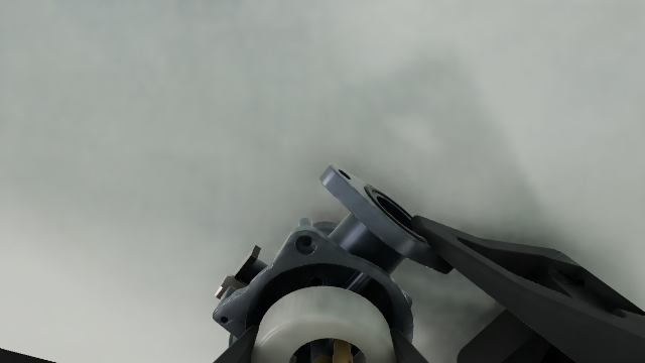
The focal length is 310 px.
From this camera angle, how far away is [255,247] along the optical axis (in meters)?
0.11

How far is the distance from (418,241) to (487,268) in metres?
0.02

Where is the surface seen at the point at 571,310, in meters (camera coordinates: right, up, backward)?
(0.069, -0.035, -0.086)

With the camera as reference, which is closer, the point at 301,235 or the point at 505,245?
the point at 301,235

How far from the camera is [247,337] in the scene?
0.09 metres

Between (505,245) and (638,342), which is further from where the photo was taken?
(505,245)

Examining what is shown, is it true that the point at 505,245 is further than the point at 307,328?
Yes

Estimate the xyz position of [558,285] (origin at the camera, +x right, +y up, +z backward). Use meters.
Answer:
(0.087, -0.039, -0.115)

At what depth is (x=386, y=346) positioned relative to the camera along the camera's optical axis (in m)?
0.08

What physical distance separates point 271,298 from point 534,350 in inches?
4.46

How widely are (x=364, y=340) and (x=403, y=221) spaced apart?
0.152 feet

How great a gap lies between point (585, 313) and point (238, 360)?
9.3 cm

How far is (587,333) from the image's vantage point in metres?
0.08

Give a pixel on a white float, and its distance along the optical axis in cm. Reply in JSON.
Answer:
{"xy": [284, 327], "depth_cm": 8.1}

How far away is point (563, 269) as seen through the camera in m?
0.12

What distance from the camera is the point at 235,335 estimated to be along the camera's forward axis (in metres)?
0.10

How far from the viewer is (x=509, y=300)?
9.1cm

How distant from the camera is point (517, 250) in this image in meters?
0.12
